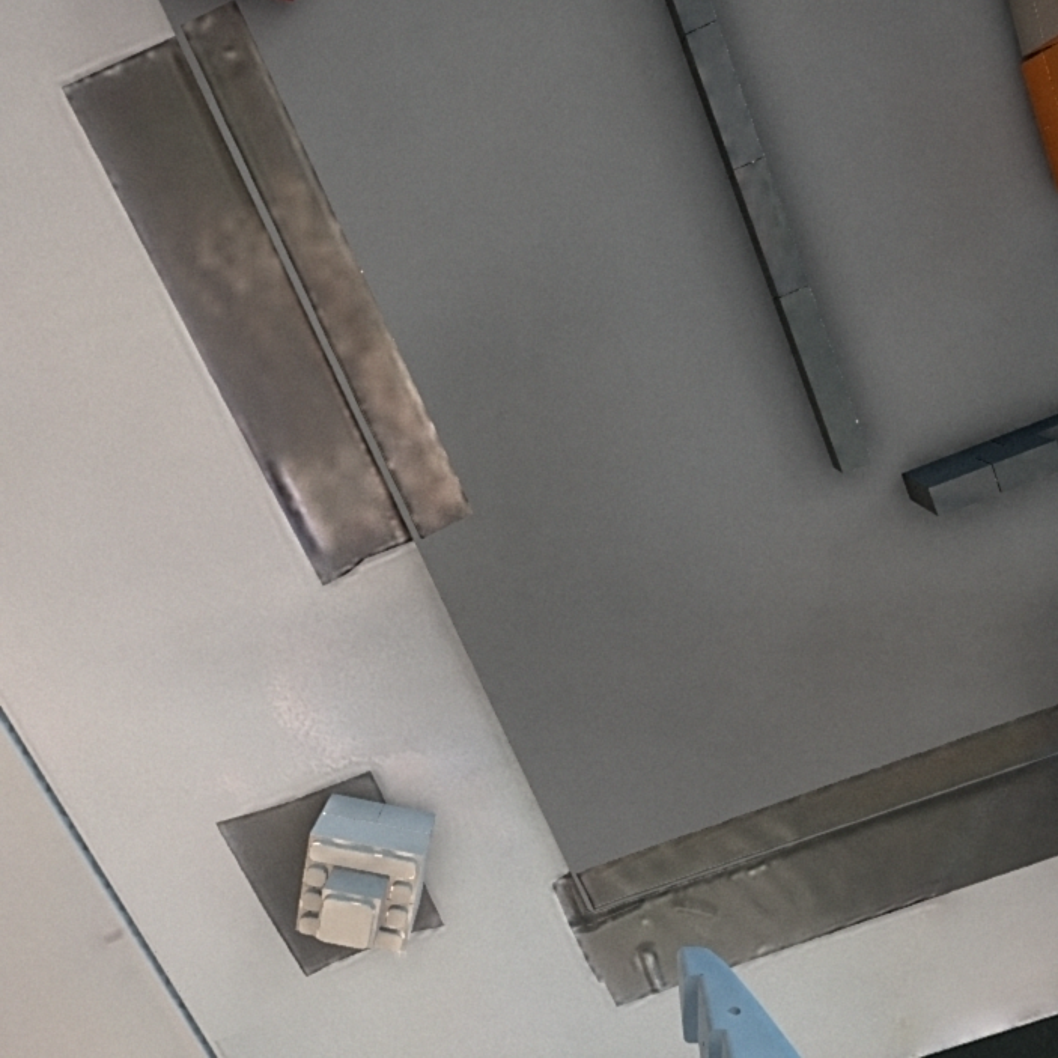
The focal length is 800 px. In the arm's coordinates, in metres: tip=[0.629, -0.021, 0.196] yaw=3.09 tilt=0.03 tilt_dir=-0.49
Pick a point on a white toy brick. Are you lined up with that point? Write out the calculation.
White toy brick: at (378, 894)
Spot straight below the gripper: (590, 659)
Offset right in the image ~ -0.056 m
Offset up in the image ~ -0.058 m
Image right, in the arm's axes = (cos(yaw), sin(yaw)) = (cos(3.09), sin(3.09)) = (-0.999, 0.052)
Image up, in the arm's axes = (-sin(yaw), cos(yaw)) = (-0.052, -0.999)
Move = offset right * image right + offset up * image up = -0.056 * (-0.999, 0.052) + (-0.058) * (-0.052, -0.999) = (0.059, 0.055) m
New position = tip + move = (0.629, -0.021) + (0.059, 0.055) = (0.688, 0.034) m
Length of the move = sqrt(0.059**2 + 0.055**2) = 0.081 m
Lined up (within 0.02 m)? 0.081 >= 0.02, so no
